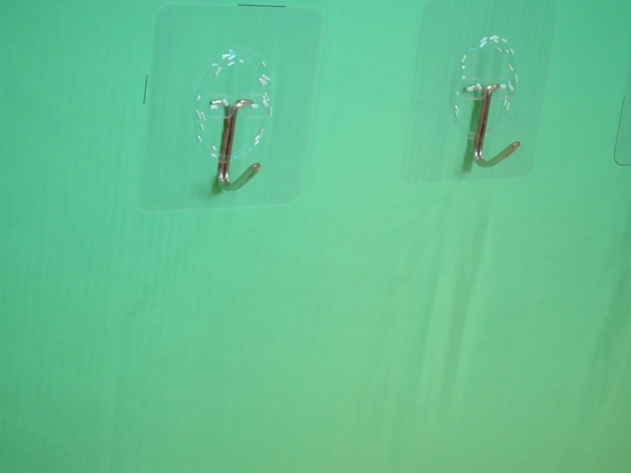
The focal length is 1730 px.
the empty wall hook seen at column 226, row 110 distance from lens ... 0.481 m.
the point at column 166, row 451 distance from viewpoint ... 0.512 m.
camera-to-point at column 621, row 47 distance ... 0.574 m.
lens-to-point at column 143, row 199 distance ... 0.481 m.
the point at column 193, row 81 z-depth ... 0.479 m.
